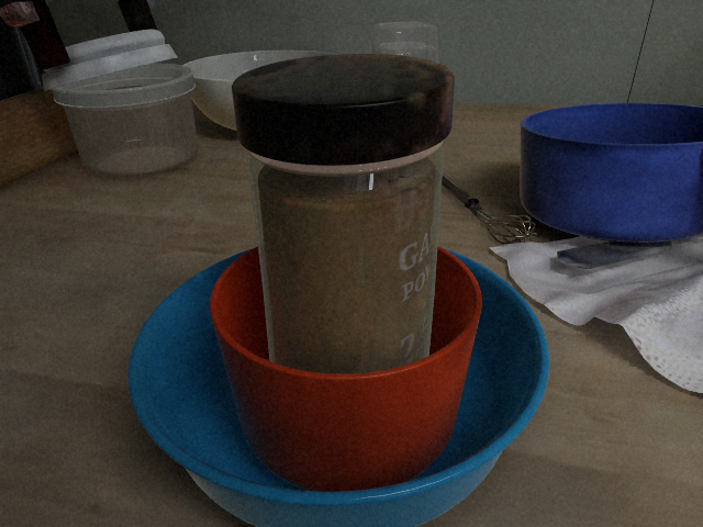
What's the 3D distance the dark utensil at 594,259 to the small metal whisk at 455,191 in inches?
4.3 inches.
What's the length of the vector from the surface at 537,323 to the surface at 613,444 in inches?
2.0 inches.
How far away from the viewer does the surface at 622,134 sit in inches?
12.7 inches.
Looking at this photo, what's the depth of the surface at 613,444 in inches?
6.6 inches.
dist the white lid at 131,55 to the deep blue bowl at 605,175 in inches?
11.5 inches.
Range to the small metal whisk at 455,191 in inches?
13.1 inches.
